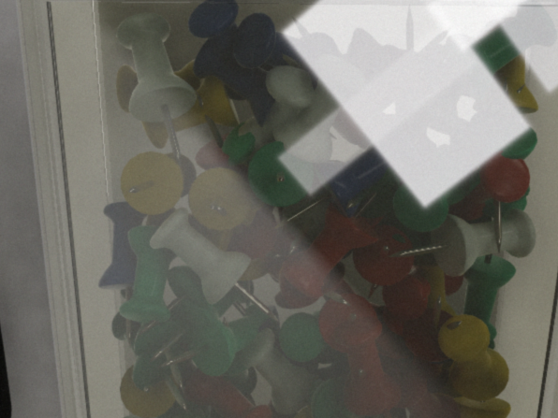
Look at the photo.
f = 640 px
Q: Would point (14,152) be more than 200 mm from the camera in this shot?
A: no
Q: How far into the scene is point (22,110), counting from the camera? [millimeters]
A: about 101 mm
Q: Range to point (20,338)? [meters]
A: about 0.113 m
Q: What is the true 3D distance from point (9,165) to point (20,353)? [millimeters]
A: about 34 mm
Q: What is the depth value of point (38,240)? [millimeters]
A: about 107 mm
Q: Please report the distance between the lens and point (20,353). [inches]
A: about 4.5 in
